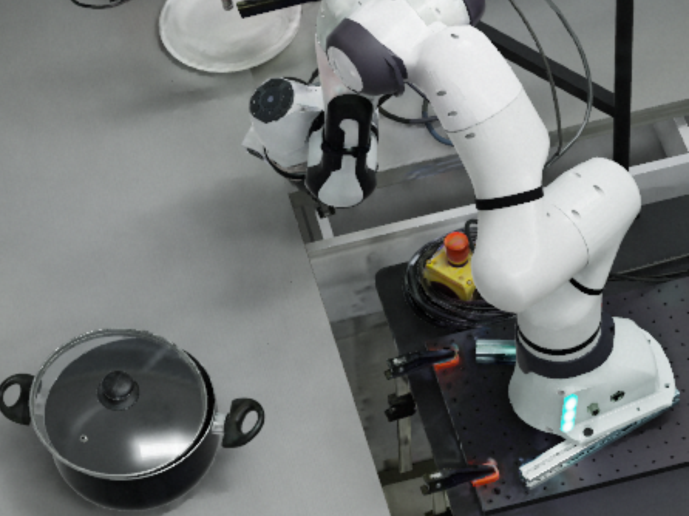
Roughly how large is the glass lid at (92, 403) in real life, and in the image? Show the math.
Real span ≈ 24.6 cm
Edge pixels: (29, 403), (206, 403)
Span in pixels = 206 - 29 = 177 px
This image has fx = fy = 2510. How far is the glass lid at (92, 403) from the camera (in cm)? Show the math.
Distance from the camera = focal length · real span / span in pixels = 2510 · 24.6 / 177 = 348.8 cm
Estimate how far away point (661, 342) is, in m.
3.525
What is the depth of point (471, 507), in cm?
340.2
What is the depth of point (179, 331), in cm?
370.6
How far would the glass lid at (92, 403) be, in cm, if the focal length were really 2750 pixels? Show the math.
Distance from the camera = focal length · real span / span in pixels = 2750 · 24.6 / 177 = 382.2 cm
